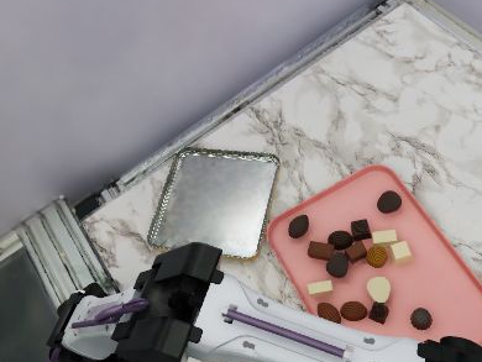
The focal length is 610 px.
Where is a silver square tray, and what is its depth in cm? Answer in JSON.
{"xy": [235, 198], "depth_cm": 97.9}
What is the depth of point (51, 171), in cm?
99.3
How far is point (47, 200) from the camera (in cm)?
102.3
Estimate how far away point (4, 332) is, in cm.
92.2
